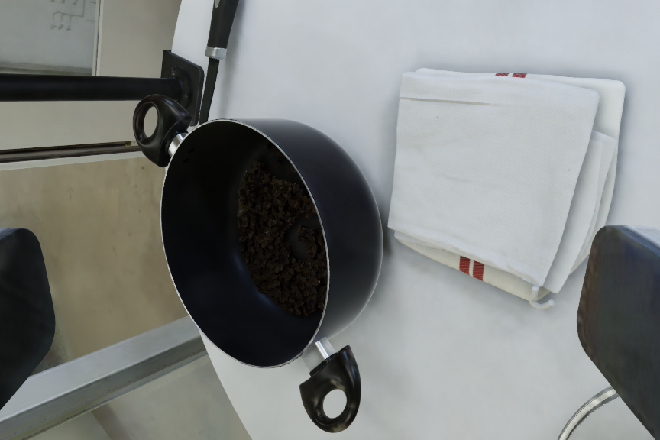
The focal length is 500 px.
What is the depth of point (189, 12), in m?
0.624
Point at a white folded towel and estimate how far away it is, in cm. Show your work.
Position in the image: (525, 209)
Endpoints: (393, 178), (611, 197)
Apparent size = sqrt((611 - 393)^2 + (197 - 178)^2) = 219 px
Real size ≈ 16.9 cm
Depth = focal length * real size / apparent size = 500 * 16.9 / 219 = 38.6 cm
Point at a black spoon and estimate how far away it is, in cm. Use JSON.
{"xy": [225, 22], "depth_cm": 55.2}
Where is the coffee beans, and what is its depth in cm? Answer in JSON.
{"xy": [252, 197], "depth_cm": 58.2}
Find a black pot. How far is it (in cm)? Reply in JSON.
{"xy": [345, 195], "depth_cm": 43.2}
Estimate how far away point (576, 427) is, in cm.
34.2
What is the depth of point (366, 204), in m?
0.450
